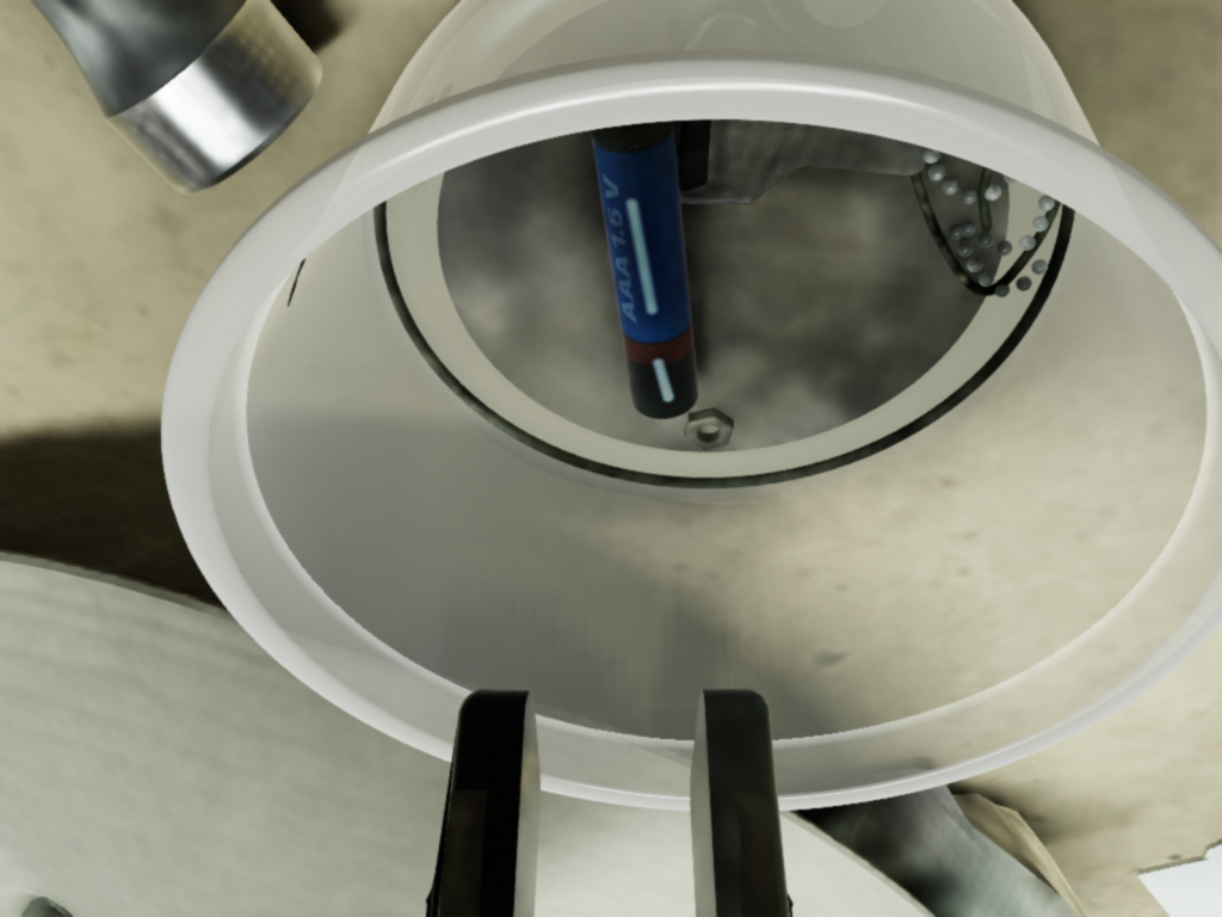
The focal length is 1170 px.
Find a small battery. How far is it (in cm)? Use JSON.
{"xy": [648, 283], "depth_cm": 16.1}
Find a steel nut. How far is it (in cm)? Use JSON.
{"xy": [711, 413], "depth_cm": 19.0}
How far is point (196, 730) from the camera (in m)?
0.183
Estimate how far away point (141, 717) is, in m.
0.186
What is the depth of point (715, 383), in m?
0.188
